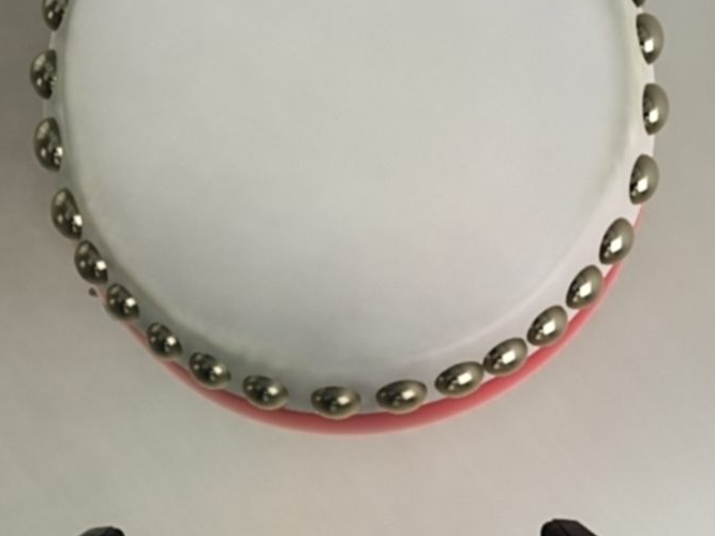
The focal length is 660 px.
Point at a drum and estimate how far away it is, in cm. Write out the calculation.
Pixel: (432, 185)
Edges: (36, 126), (663, 126)
Size in pixels = 663 - 36 = 627 px
Real size ≈ 11.7 cm
Depth = focal length × real size / size in pixels = 660 × 11.7 / 627 = 12.3 cm
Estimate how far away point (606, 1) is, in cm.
11.8
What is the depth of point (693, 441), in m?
0.223
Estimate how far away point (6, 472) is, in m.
0.232
